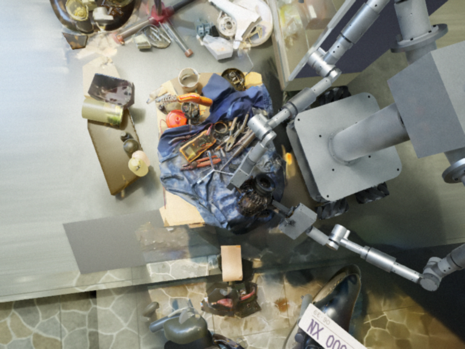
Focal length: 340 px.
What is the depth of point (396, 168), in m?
1.79
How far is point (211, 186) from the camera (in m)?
1.47
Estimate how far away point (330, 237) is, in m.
1.40
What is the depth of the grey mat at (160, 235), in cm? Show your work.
True size ≈ 76.0 cm
Opposite edges: (72, 249), (214, 227)
Size in the image = √((214 − 72)² + (249 − 227)²) = 144 px
Depth = focal length × true size ÷ size in the image = 340 × 76.0 ÷ 144 = 179.4 cm
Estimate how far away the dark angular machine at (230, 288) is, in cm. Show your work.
True size ≈ 30.0 cm
Opposite edges: (205, 293), (257, 284)
Size in the image = √((257 − 205)² + (293 − 284)²) = 53 px
Depth = focal length × true size ÷ size in the image = 340 × 30.0 ÷ 53 = 192.5 cm
